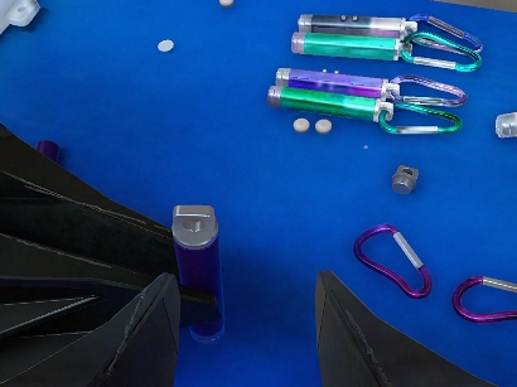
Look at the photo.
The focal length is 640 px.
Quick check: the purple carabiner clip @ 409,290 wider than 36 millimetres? no
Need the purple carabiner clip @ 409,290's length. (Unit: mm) 45 millimetres
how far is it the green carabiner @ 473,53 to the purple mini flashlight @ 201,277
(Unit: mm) 262 millimetres
